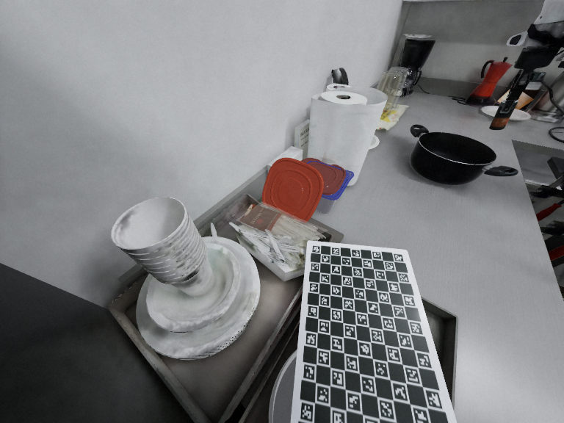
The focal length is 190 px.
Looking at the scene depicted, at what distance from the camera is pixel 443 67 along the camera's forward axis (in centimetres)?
136.1

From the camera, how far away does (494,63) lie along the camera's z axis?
1145 mm

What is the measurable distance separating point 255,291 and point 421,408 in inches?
10.87

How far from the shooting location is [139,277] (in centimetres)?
38.3

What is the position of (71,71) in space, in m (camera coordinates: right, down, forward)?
(-0.244, -0.162, 0.217)

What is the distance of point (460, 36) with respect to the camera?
124.0 cm

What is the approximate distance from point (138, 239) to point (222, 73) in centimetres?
34.0

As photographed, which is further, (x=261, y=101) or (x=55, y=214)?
(x=261, y=101)

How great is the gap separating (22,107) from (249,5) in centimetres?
38.8

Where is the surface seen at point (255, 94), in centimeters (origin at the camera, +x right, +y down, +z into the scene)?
(-6.6, -28.8, 46.0)

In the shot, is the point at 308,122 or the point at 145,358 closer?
the point at 145,358

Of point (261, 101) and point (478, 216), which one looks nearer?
point (261, 101)

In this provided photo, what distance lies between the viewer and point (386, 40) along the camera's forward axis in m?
1.142

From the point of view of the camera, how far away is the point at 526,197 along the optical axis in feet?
2.163

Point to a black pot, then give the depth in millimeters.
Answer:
(445, 165), 649 millimeters

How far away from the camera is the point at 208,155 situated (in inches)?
16.61

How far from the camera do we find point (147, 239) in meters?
0.272

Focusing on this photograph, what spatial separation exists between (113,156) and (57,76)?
100mm
